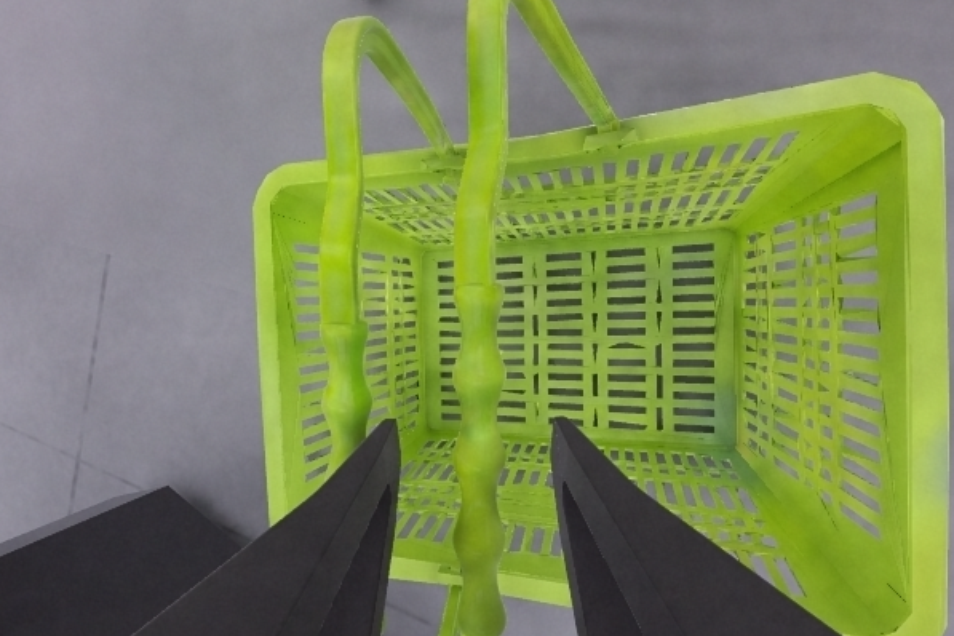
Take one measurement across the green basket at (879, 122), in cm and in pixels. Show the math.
Physical size ≈ 35.0 cm
Edges: (260, 367), (947, 354)
Size in pixels = √((947 - 260)² + (367 - 354)²) = 687 px
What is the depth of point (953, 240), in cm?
33.3
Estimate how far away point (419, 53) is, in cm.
44.7
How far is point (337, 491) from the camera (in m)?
0.07
